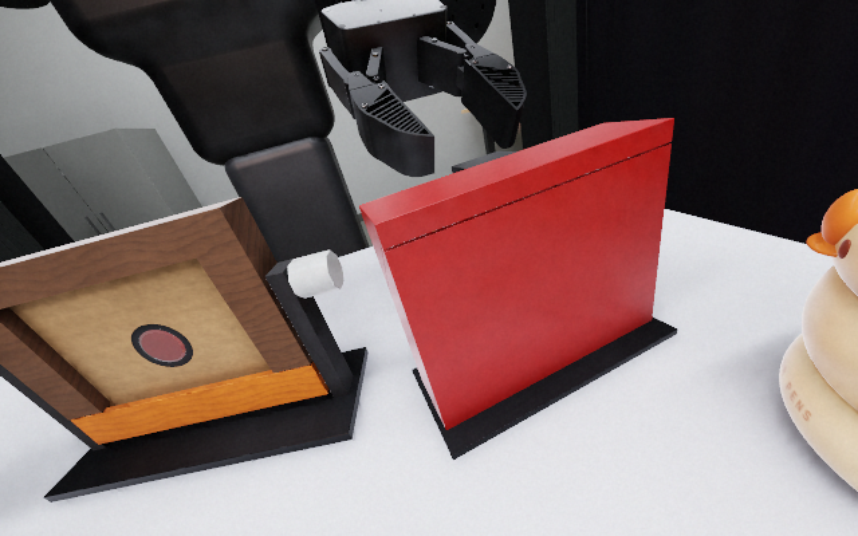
[INFO] max dimension of the wooden strip: 15.9cm
[INFO] the box camera range: 14.8cm
[INFO] the wooden strip camera depth: 19.0cm
[INFO] line length the wooden strip at 166,418 to the box at 569,278: 25.3cm
